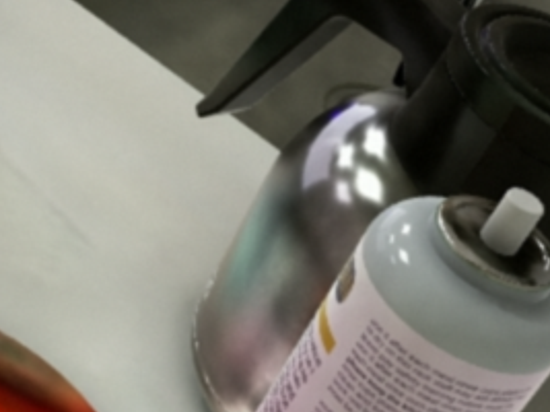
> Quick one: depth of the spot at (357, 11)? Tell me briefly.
It's roughly 579 millimeters from the lens.
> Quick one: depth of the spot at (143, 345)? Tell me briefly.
It's roughly 594 millimeters from the lens.
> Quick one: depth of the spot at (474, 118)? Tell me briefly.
It's roughly 509 millimeters from the lens.
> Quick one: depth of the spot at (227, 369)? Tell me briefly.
It's roughly 565 millimeters from the lens.
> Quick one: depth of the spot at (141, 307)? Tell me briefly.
It's roughly 612 millimeters from the lens.
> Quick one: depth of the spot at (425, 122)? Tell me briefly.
It's roughly 529 millimeters from the lens.
